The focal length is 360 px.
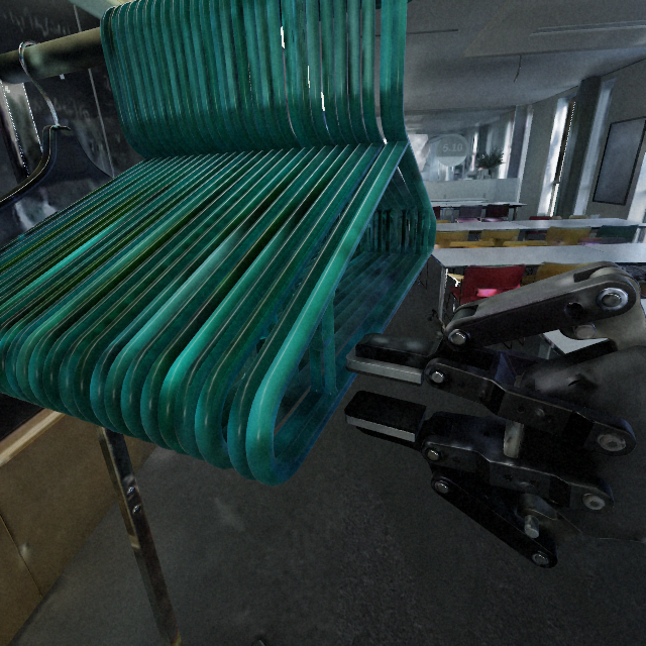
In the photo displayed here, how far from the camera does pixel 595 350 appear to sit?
0.433 feet

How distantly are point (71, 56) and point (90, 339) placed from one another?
329mm

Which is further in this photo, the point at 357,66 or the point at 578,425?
the point at 357,66

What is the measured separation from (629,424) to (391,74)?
21.5 cm

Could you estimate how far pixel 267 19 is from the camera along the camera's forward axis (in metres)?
0.23

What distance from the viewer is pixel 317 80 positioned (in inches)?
9.22

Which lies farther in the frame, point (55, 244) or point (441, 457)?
point (55, 244)

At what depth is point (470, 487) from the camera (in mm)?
164

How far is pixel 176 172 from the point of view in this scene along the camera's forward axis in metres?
0.29

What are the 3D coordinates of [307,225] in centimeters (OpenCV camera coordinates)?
(-0.8, -5.0, 18.5)

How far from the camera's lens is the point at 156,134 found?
0.986 ft

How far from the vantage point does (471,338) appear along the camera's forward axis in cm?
13.5

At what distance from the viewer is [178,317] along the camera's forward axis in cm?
14.8

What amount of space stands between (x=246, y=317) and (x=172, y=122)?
0.23m

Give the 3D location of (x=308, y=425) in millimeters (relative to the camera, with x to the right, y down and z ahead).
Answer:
(-6, 42, 150)

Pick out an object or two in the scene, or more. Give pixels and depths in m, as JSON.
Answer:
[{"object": "clothes rack", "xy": [140, 544], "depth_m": 0.612}, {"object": "teal hanger", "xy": [260, 423], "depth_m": 0.111}]

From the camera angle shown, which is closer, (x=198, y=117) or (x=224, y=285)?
(x=224, y=285)

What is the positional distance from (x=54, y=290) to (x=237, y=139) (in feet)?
0.56
